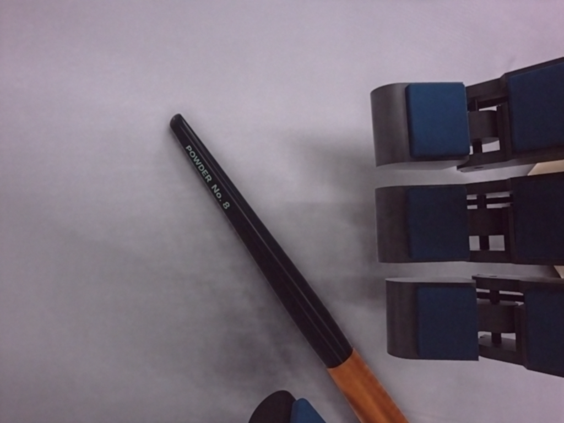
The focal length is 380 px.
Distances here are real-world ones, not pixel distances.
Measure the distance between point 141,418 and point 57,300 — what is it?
4.6 centimetres

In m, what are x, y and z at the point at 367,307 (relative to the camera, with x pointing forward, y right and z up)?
(0.151, 0.034, -0.038)

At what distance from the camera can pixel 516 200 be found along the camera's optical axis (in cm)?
11.1

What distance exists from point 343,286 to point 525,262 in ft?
0.204

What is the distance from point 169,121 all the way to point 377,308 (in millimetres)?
108

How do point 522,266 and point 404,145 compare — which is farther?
point 522,266

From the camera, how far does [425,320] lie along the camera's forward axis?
11.7cm

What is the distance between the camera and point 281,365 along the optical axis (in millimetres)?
137

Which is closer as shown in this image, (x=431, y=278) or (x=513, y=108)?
(x=513, y=108)

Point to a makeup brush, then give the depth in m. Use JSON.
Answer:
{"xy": [278, 269], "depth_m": 0.130}

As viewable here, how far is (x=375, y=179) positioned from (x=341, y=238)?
0.031 m

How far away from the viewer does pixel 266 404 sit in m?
0.106

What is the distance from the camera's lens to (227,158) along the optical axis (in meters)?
0.141

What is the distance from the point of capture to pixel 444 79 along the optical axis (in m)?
0.181

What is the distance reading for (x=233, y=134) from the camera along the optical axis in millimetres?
143

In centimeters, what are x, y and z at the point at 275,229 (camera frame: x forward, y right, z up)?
(14.3, -0.3, -0.7)

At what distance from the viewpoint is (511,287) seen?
12.0cm

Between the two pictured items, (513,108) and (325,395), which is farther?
(325,395)
